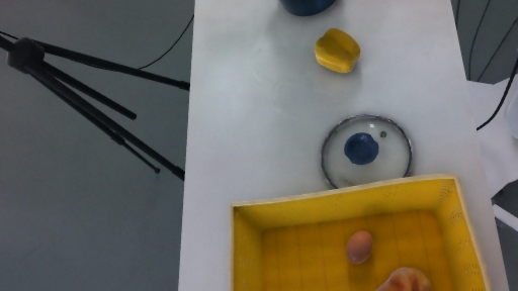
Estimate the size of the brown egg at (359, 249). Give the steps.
Physical size ≈ 5.3 cm
Edges: (359, 231), (359, 263)
Apparent size = 263 - 231 = 32 px
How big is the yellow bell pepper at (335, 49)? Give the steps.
Physical size ≈ 9.0 cm
Edges: (317, 40), (357, 60)
Apparent size = sqrt((357 - 317)^2 + (60 - 40)^2) = 45 px
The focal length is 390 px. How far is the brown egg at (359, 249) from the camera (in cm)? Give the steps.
Depth = focal length * physical size / apparent size = 390 * 5.3 / 32 = 64.6 cm
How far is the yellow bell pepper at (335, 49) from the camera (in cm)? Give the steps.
Depth = focal length * physical size / apparent size = 390 * 9.0 / 45 = 78.0 cm
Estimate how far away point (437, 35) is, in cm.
77.2
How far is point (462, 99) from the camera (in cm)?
71.7
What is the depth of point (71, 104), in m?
1.170
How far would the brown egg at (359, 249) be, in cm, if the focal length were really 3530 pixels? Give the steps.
Depth = focal length * physical size / apparent size = 3530 * 5.3 / 32 = 584.7 cm
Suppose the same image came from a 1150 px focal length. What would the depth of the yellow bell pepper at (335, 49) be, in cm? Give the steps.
Depth = focal length * physical size / apparent size = 1150 * 9.0 / 45 = 230.0 cm
